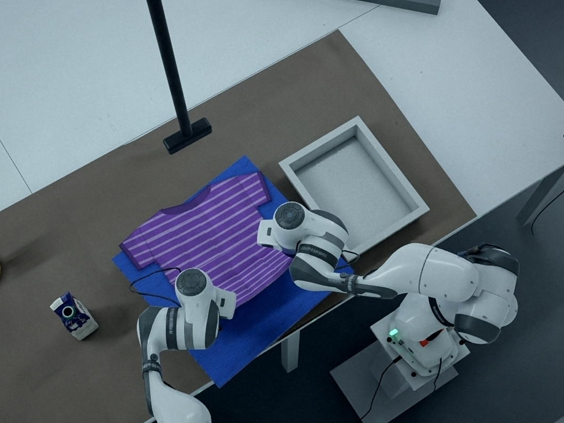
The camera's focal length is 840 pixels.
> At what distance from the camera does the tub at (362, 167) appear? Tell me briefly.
Estimated at 9 feet.
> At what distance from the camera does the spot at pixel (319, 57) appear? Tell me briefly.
Estimated at 9 feet.
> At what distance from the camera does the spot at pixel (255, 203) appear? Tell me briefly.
Estimated at 8 feet.
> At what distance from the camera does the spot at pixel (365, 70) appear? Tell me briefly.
Estimated at 9 feet.
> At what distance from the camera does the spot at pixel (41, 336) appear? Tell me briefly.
Estimated at 8 feet.
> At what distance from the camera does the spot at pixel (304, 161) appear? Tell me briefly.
Estimated at 8 feet.
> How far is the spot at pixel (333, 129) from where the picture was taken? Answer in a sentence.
Its depth is about 9 feet.
